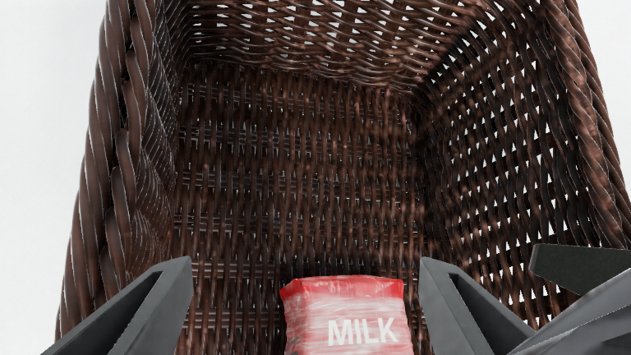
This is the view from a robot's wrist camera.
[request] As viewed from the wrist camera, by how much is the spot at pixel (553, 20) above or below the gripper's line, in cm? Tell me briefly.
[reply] Nudge it 5.6 cm up.
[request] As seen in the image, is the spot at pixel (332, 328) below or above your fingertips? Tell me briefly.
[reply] In the image, the spot at pixel (332, 328) is below the fingertips.
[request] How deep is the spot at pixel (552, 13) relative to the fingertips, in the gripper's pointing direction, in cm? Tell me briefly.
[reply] 13.2 cm in the pointing direction.
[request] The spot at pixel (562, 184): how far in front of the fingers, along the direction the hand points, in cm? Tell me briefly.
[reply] 10.2 cm from the fingertips.
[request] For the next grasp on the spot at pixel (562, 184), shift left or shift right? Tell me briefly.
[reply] The answer is right.
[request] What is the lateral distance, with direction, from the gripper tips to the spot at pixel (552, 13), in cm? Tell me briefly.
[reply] Maybe 10.3 cm right.
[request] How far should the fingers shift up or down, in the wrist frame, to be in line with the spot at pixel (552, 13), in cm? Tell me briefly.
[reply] You need 5.9 cm up.
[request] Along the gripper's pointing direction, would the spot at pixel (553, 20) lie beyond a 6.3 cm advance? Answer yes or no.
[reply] Yes
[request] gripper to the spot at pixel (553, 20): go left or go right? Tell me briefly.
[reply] Hmm, right.
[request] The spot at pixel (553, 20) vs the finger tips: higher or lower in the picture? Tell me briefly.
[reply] In the picture, the spot at pixel (553, 20) appears higher than the finger tips.
